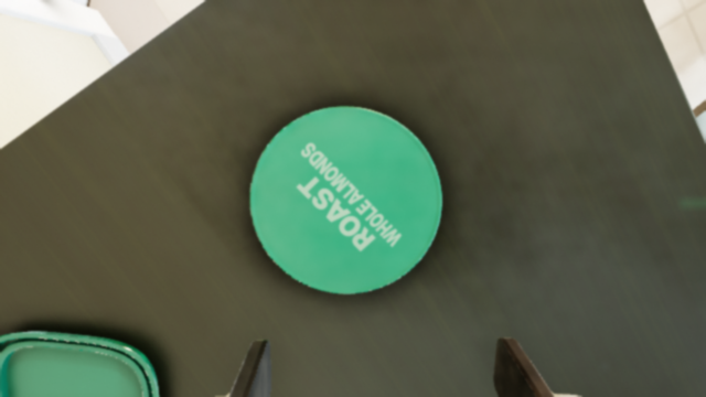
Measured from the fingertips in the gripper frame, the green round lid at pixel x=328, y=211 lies 2.3 centimeters to the left, 4.5 centimeters up and 3.4 centimeters forward.
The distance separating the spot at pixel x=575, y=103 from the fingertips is 13.4 centimeters.
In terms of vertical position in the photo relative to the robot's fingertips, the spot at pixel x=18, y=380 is further down.
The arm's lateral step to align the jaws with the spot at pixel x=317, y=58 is 2.7 centimeters to the left.
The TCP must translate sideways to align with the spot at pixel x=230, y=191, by 7.0 centimeters to the left.
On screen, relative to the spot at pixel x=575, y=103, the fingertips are lower.
